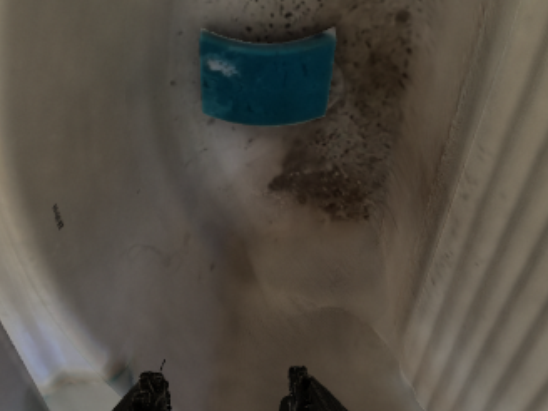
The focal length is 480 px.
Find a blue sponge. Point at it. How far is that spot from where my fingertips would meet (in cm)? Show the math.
Where the fingertips would meet: pixel (226, 397), depth ≈ 9.5 cm
Blue sponge: pixel (286, 86), depth ≈ 41.0 cm
Forward = object depth − fingertip depth = 41.0 − 9.5 = 31.5 cm
Right of the fingertips ≈ 5.3 cm
Down from the fingertips ≈ -14.5 cm
Distance = √(forward² + right² + down²) = √(31.5² + 5.3² + (-14.5)²) = 35.1 cm
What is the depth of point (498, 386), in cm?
29.2
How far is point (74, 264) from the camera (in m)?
0.33
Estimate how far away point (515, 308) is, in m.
0.26
